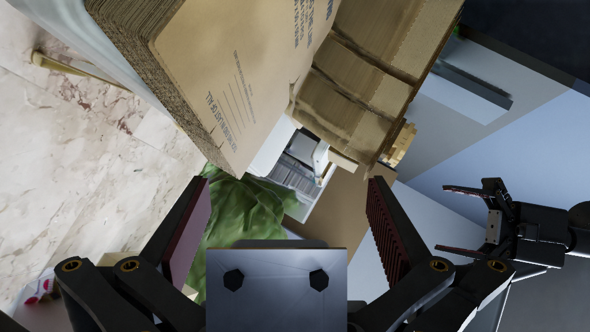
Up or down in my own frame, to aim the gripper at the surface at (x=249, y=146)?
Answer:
Down
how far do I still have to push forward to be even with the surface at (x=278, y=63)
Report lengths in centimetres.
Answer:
About 13.3 cm
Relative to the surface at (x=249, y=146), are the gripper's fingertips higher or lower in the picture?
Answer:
Lower
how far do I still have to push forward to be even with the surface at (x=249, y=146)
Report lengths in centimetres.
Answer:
About 15.1 cm
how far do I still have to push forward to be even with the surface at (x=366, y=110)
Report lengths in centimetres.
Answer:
About 26.2 cm
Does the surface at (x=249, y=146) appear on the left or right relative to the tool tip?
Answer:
Left
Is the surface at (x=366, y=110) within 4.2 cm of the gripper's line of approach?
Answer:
No
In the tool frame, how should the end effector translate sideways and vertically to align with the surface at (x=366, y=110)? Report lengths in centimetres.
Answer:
9.1 cm to the right / 3.4 cm down
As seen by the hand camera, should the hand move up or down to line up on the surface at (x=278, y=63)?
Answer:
Up
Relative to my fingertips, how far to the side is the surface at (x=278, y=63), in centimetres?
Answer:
1.1 cm to the left
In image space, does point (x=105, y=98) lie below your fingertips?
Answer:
No
